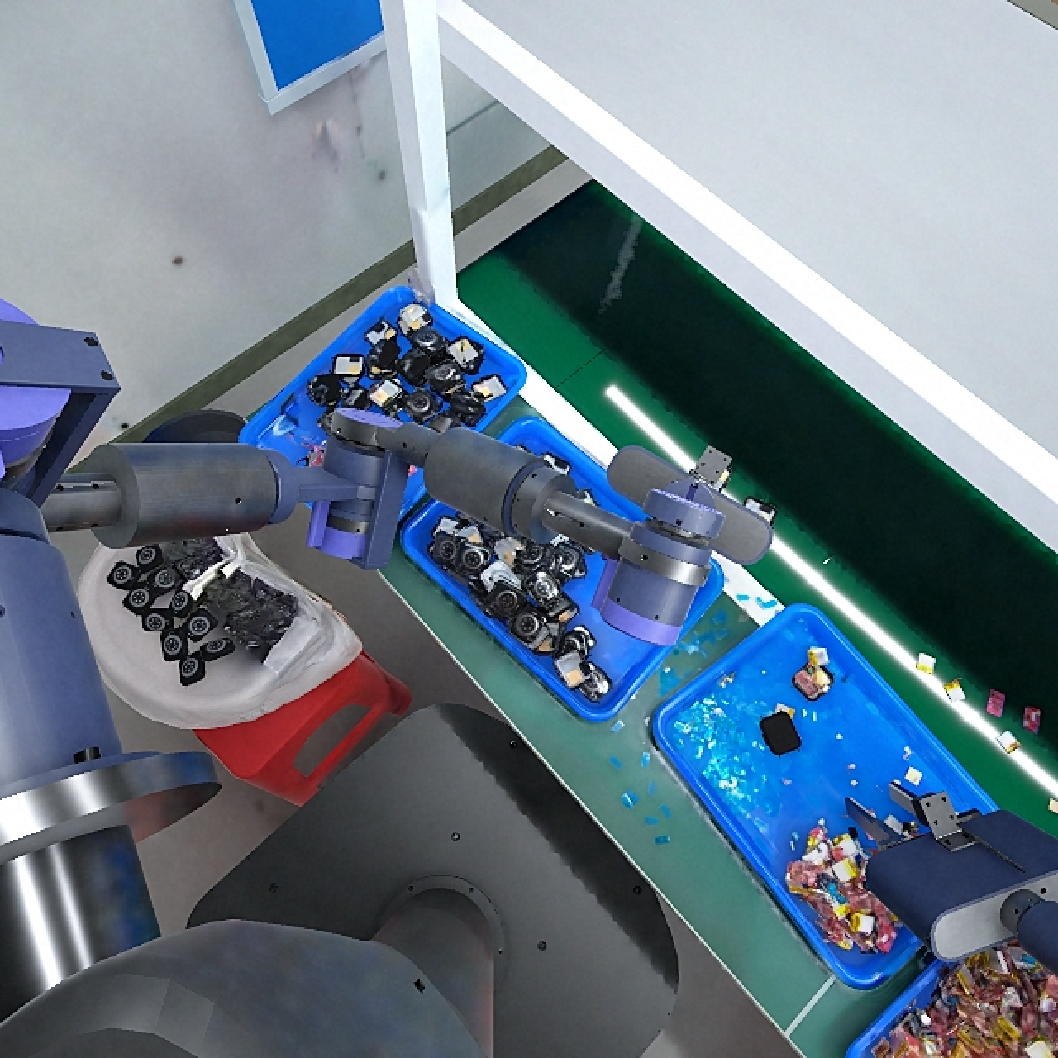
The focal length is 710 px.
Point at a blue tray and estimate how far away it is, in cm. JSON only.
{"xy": [761, 810], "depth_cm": 77.5}
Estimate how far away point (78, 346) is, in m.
0.383
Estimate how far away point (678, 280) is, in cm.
104.3
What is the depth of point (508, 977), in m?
1.018
